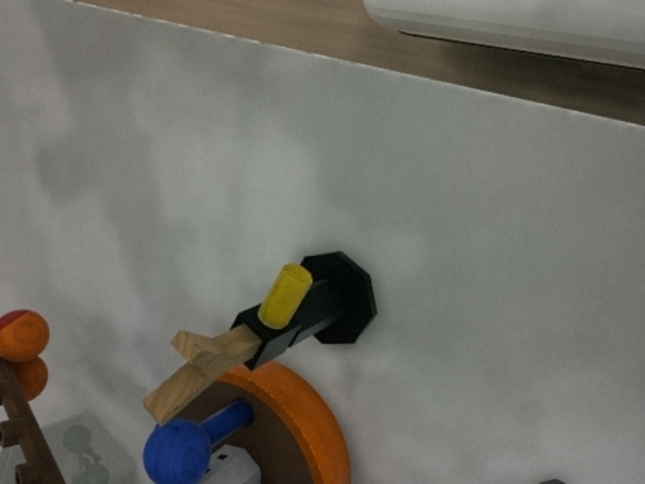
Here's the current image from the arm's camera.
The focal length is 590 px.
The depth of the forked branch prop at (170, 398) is 24.3 cm.
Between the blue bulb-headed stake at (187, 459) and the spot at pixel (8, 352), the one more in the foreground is the blue bulb-headed stake at (187, 459).
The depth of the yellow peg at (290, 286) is 26.2 cm.
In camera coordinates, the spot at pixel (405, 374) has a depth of 32.4 cm.
